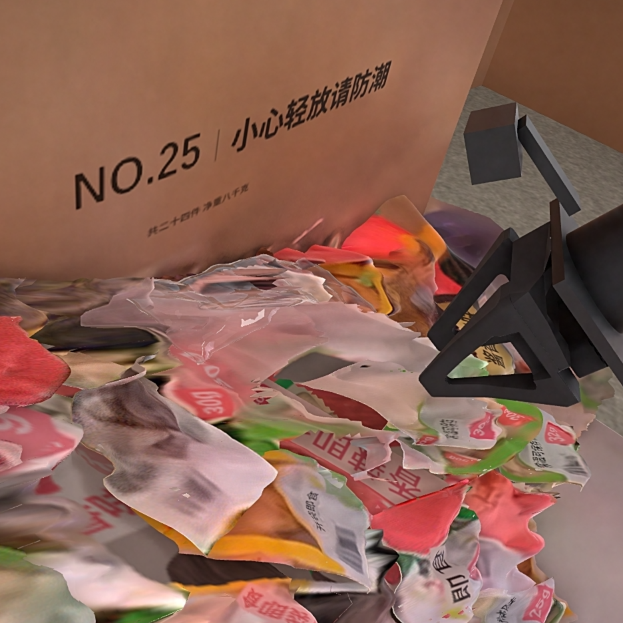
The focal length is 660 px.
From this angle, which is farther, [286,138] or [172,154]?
[286,138]

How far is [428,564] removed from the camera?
0.349 m

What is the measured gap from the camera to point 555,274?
0.291 m

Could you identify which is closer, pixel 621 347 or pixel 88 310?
pixel 621 347

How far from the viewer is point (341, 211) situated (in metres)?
0.649

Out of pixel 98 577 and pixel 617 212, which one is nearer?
pixel 98 577

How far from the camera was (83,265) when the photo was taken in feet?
1.357

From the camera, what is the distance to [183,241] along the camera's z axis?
18.61 inches

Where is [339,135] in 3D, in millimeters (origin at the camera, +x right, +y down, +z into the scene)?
(24, -151, 565)

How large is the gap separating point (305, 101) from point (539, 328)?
27.7cm

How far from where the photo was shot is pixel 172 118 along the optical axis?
1.307 ft

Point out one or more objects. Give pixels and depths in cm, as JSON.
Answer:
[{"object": "translucent packet", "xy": [124, 424], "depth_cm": 30.4}]

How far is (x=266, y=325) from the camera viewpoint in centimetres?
42.7

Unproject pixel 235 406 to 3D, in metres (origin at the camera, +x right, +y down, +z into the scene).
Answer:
(-0.043, 0.055, 0.377)

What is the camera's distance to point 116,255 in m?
0.429

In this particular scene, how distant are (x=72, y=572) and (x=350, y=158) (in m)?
0.444

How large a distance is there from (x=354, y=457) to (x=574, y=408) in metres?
0.305

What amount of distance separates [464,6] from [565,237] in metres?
0.377
